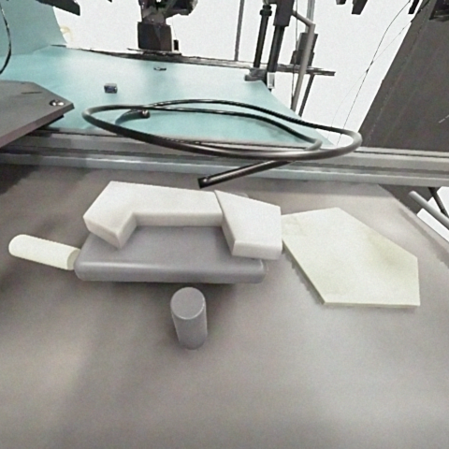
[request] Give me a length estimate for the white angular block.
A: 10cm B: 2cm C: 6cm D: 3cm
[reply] C
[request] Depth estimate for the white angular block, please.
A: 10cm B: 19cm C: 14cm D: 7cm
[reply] D
